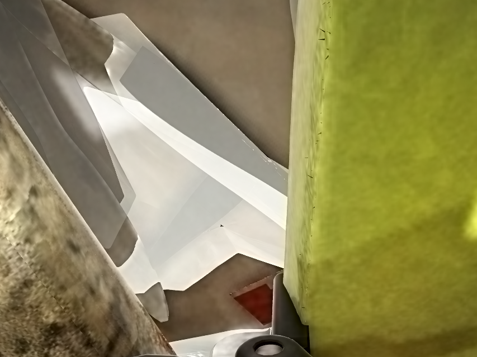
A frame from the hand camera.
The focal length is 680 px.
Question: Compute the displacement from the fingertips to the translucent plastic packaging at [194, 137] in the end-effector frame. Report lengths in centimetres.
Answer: left: 7.0 / up: 2.2 / forward: 9.5

